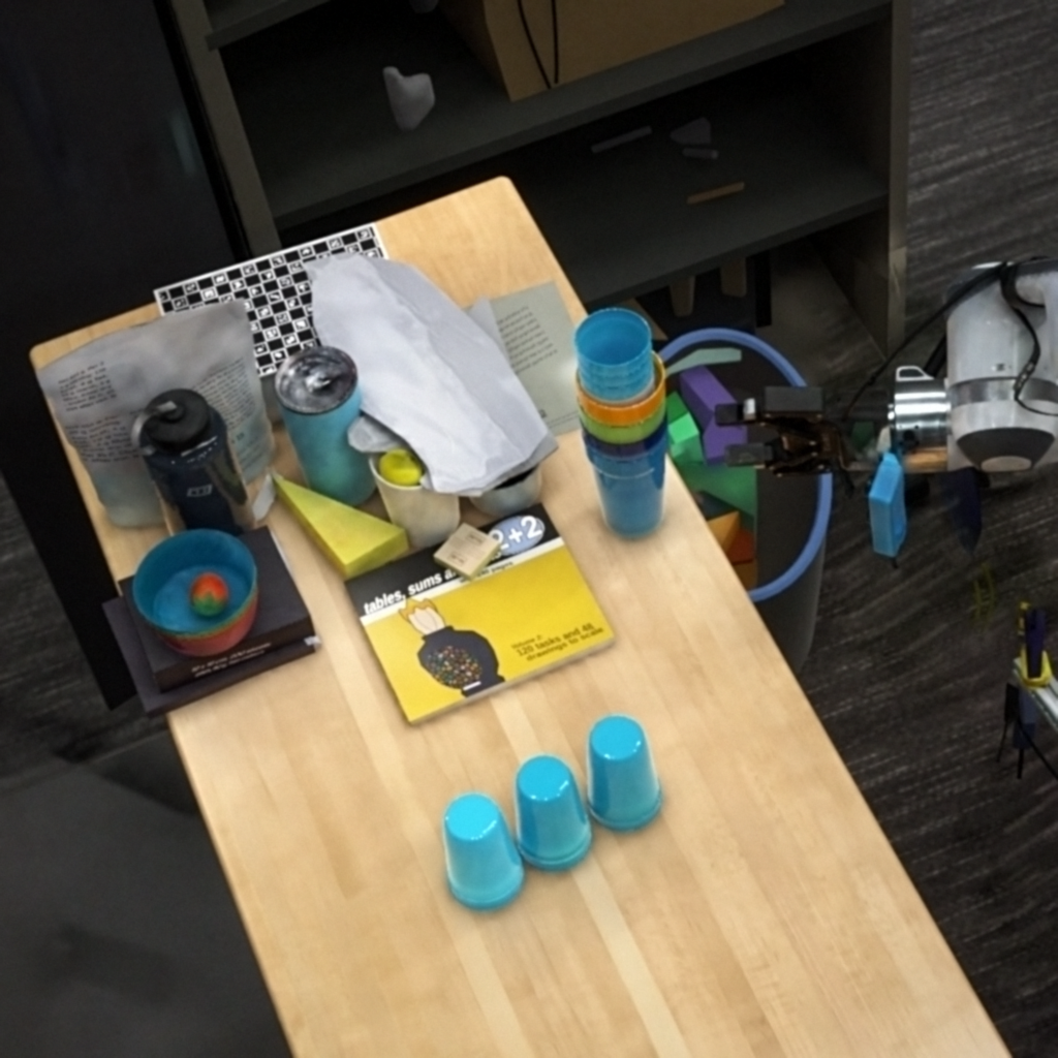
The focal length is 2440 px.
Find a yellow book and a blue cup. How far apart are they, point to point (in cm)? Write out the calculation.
Yellow book: pixel (412, 618), depth ≈ 252.0 cm
Blue cup: pixel (620, 335), depth ≈ 240.0 cm
Difference across the image ≈ 35.2 cm
Depth difference = 252.0 − 240.0 = 12.0 cm
Distance = √(difference across the image² + depth difference²) = √(35.2² + 12.0²) = 37.2 cm
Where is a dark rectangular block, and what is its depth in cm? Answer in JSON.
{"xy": [152, 697], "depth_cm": 248.6}
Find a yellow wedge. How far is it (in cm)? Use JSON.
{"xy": [359, 549], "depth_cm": 254.7}
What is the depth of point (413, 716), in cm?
245.0
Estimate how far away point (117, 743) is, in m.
3.702
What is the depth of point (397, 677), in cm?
247.9
